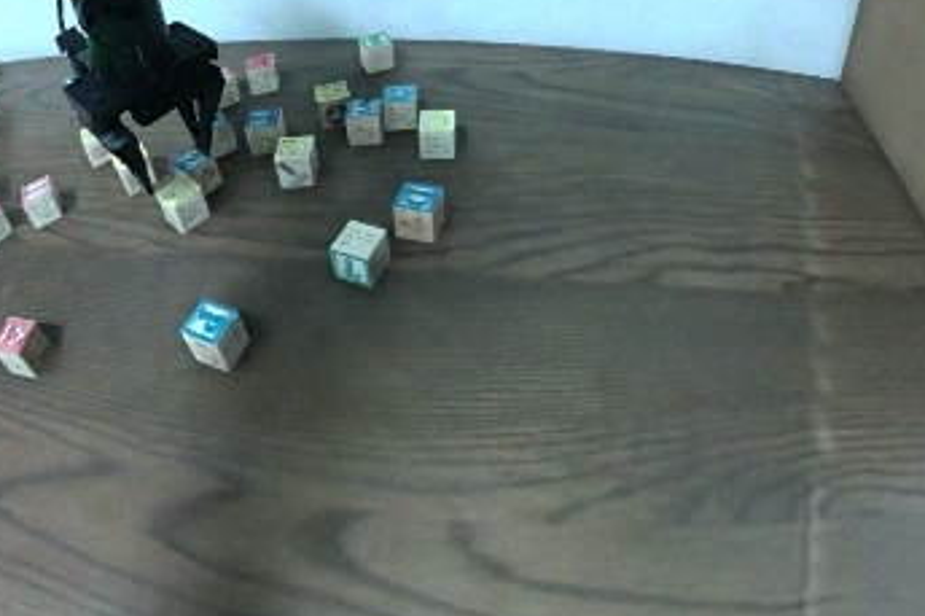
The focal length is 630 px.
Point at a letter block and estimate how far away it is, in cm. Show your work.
Pixel: (423, 221)
Edge pixels: (414, 239), (422, 183)
Span in the image = sqrt((422 - 414)**2 + (239 - 183)**2) = 57 px
True span ~ 4.2 cm
Depth = focal length * true span / span in the image = 630 * 4.2 / 57 = 46.4 cm
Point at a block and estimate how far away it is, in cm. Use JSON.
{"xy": [173, 200], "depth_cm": 45.5}
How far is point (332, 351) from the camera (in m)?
0.401
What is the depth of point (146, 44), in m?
0.341
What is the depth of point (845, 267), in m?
0.463
